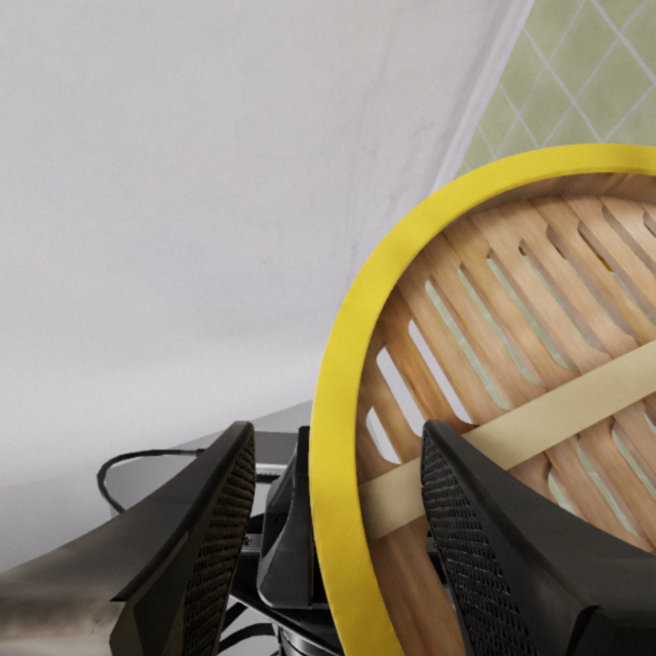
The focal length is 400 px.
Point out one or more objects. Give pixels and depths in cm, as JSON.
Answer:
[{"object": "bamboo steamer basket", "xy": [599, 227], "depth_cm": 15.9}]

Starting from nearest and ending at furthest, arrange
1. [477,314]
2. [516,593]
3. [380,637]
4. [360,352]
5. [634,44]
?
[516,593]
[380,637]
[360,352]
[477,314]
[634,44]

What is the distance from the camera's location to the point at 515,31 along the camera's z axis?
31.9cm

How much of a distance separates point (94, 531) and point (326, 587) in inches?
2.08

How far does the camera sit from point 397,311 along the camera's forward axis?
0.142 m

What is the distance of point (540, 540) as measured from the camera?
0.200ft

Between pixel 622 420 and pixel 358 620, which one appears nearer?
pixel 358 620

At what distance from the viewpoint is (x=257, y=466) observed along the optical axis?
0.253 m

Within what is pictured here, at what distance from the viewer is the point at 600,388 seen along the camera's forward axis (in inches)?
5.05

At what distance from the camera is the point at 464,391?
5.16 inches

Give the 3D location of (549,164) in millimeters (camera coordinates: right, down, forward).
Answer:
(79, -58, 141)

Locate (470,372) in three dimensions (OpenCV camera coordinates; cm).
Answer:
(4.8, 1.5, 13.4)

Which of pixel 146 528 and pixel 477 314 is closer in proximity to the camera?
pixel 146 528

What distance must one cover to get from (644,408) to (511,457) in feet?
0.172

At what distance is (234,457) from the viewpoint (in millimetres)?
91

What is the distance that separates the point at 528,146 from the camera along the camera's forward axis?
34.4 centimetres

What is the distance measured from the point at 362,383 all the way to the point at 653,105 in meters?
0.258

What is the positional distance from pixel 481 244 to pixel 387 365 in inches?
39.35
